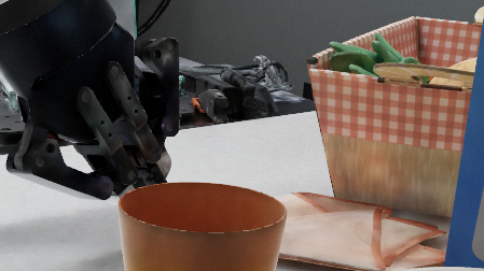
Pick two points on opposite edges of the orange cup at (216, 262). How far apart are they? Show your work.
Actual size ≈ 7.0 cm
Edges: (122, 253), (275, 268)
Size in the image = √((275 − 122)² + (268 − 253)²) = 154 px
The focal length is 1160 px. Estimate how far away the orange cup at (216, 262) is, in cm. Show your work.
Depth = focal length × actual size / size in the image = 1160 × 7.0 / 154 = 52.7 cm
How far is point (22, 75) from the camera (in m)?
0.633
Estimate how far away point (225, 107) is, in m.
1.282
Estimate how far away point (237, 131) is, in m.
0.990
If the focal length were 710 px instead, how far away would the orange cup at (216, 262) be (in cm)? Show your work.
Depth = focal length × actual size / size in the image = 710 × 7.0 / 154 = 32.3 cm
